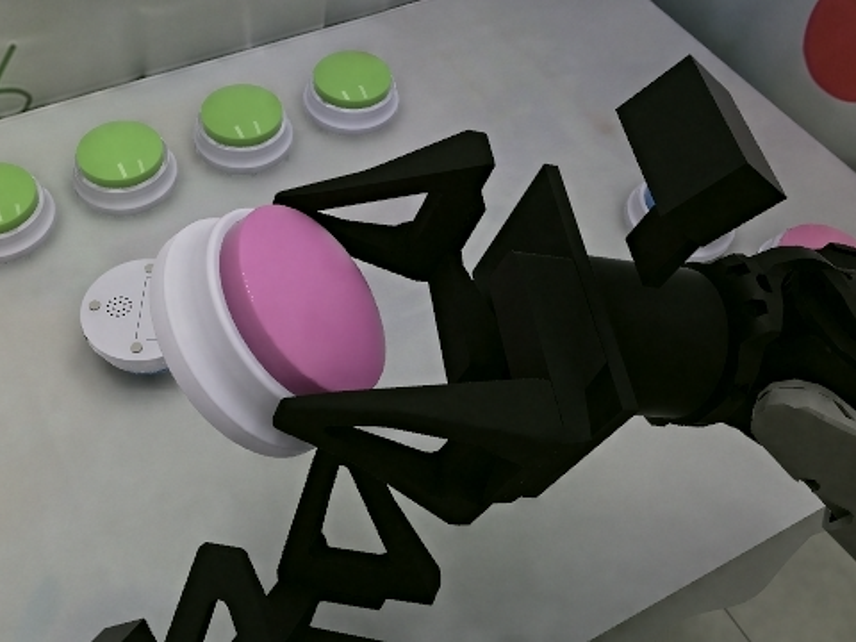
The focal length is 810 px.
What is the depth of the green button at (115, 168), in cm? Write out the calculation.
Actual size ≈ 8.4 cm
Edge pixels: (73, 168), (177, 168)
Size in pixels = 177 − 73 = 104 px
Depth = focal length × actual size / size in pixels = 810 × 8.4 / 104 = 65.4 cm
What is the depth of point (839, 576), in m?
1.261
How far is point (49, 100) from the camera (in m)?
0.746
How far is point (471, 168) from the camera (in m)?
0.282
